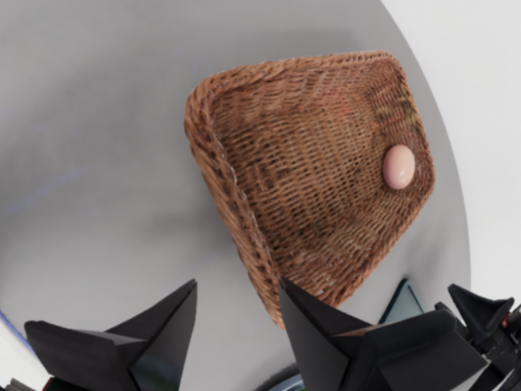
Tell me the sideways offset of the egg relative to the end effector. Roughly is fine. 19 cm right.
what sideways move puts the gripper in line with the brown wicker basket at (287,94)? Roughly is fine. 4 cm right.
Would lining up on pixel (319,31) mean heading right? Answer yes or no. Yes.
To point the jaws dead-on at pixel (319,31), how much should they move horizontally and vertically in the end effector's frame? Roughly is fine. 11 cm right and 23 cm up.
